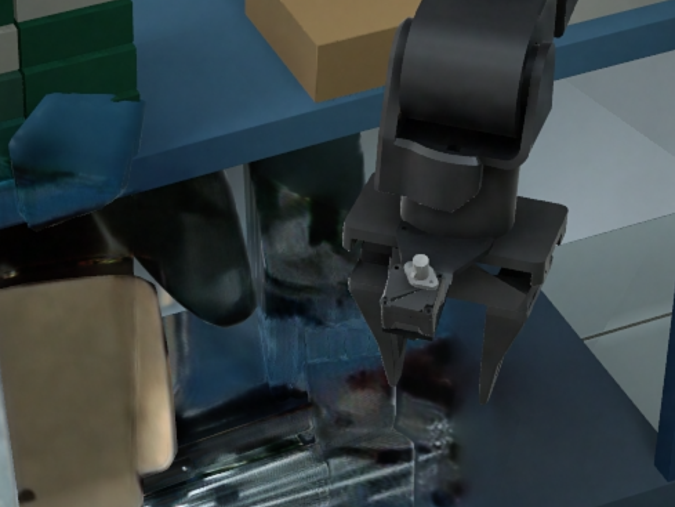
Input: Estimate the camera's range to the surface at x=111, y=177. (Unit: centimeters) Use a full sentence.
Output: The surface at x=111, y=177 sits 257 centimetres from the camera.
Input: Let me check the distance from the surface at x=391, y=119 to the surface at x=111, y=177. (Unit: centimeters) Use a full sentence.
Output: Measured in 3D, the distance from the surface at x=391, y=119 to the surface at x=111, y=177 is 111 centimetres.
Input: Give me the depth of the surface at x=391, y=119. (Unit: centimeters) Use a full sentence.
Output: In this image, the depth of the surface at x=391, y=119 is roughly 149 centimetres.
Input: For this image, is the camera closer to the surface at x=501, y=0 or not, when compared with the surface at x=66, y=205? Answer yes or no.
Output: Yes.
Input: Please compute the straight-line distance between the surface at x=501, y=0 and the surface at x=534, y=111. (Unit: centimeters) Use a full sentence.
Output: Between the surface at x=501, y=0 and the surface at x=534, y=111, the distance is 6 centimetres.
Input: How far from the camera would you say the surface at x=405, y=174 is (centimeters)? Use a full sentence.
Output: The surface at x=405, y=174 lies at roughly 150 centimetres from the camera.
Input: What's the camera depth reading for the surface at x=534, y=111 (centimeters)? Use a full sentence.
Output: The depth of the surface at x=534, y=111 is 147 centimetres.
